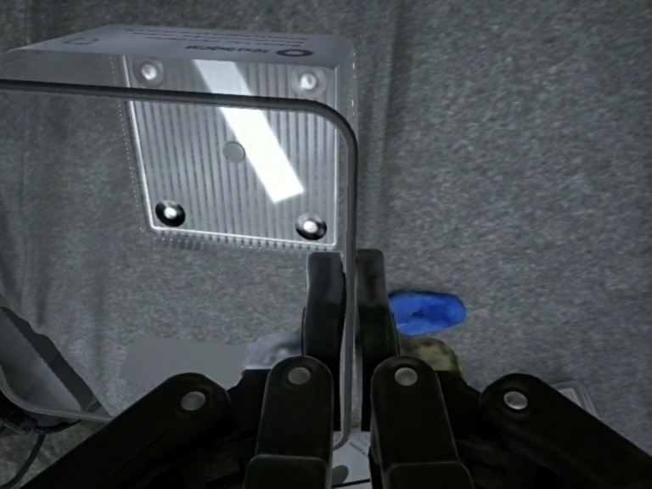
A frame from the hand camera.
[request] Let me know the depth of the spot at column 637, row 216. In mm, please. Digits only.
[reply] 354
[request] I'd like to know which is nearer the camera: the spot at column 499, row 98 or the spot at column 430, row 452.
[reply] spot at column 430, row 452
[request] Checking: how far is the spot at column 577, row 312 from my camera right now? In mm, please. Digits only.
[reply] 396
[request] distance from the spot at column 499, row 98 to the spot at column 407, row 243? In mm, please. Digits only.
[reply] 99
